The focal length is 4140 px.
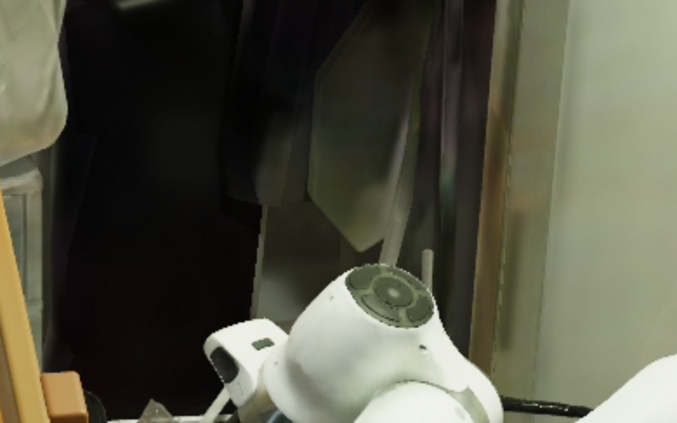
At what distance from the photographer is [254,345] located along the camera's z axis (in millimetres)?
3252

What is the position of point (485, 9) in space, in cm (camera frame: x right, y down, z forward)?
(17.8, -24.5, 502.8)

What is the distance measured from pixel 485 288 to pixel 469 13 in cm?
34.9

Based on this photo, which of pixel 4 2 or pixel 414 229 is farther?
pixel 414 229

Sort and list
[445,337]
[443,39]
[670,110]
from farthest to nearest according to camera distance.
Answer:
[443,39]
[670,110]
[445,337]

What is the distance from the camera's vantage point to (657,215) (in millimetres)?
4812

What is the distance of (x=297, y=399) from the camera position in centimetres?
318.8

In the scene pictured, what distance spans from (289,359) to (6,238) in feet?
1.66

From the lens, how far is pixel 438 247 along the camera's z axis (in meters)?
5.08

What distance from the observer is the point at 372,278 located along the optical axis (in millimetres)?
3152

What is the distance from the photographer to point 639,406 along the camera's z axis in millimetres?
3041

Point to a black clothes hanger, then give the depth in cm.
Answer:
[94, 408], 366.0 cm

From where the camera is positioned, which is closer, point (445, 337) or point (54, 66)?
point (445, 337)

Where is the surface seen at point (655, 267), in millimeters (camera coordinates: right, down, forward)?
(371, 66, 4852)

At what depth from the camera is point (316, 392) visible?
3.17 meters

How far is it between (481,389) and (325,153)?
201.5cm

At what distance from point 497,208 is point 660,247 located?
19.6cm

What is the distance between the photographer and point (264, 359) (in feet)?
10.63
